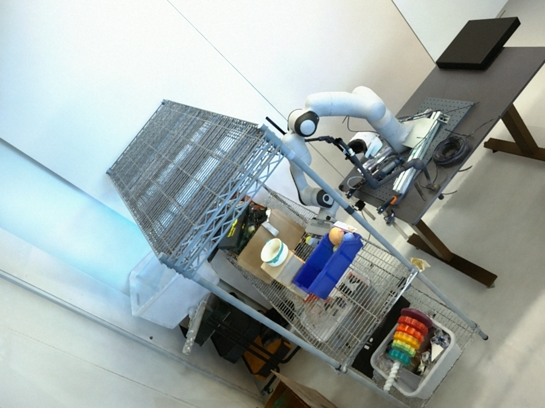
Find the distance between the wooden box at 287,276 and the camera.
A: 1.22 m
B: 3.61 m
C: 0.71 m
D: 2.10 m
D
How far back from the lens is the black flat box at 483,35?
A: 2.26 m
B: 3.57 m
A
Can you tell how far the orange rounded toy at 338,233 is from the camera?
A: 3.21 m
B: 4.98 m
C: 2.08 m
C
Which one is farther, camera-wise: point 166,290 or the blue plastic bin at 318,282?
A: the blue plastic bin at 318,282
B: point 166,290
B
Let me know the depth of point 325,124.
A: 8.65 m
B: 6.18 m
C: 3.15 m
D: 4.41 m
C
